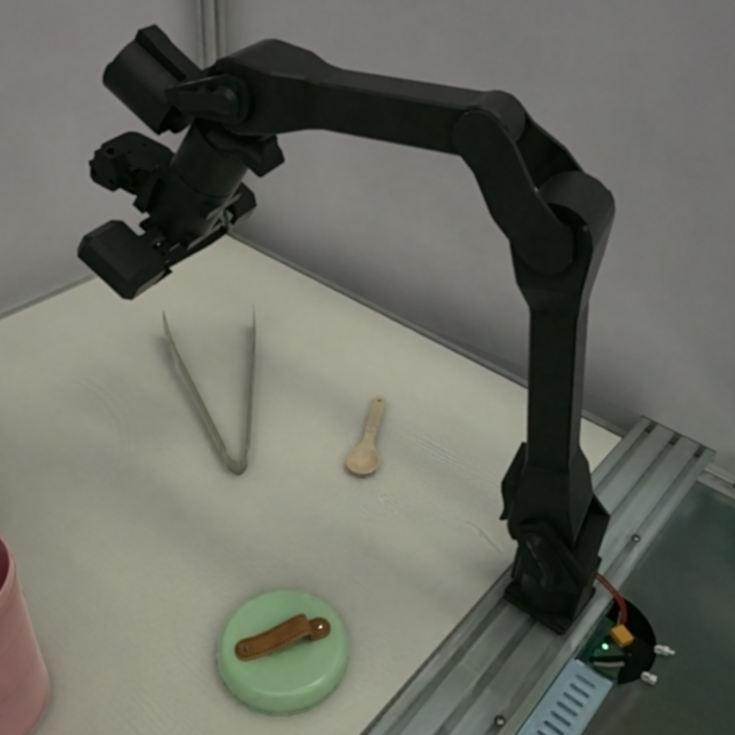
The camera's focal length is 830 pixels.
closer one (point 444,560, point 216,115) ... Point 216,115
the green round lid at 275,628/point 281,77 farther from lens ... The green round lid at 275,628
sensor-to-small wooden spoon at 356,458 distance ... 909 mm
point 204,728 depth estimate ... 665 mm
